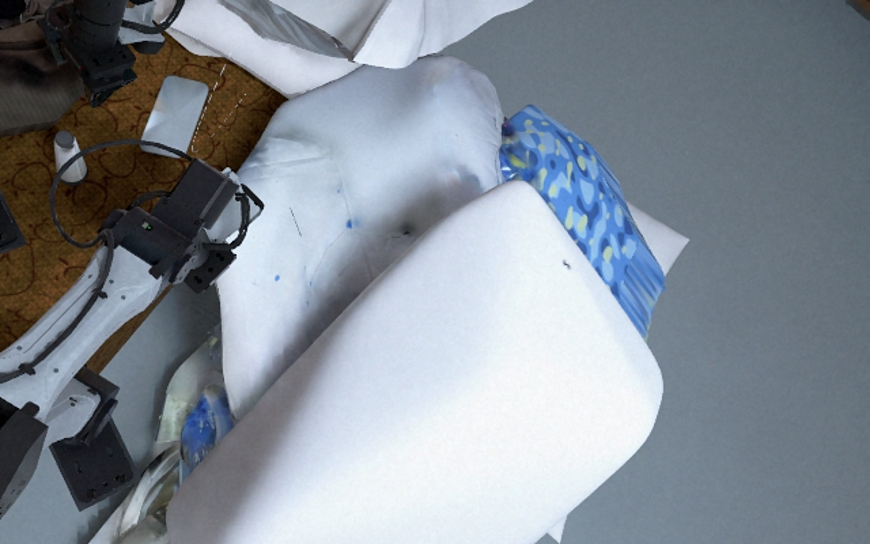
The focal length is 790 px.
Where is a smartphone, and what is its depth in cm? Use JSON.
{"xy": [180, 110], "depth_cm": 133.3}
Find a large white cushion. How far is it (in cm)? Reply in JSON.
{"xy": [420, 435], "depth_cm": 87.4}
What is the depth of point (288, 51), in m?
1.287
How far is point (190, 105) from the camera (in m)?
1.342
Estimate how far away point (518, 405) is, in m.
0.875
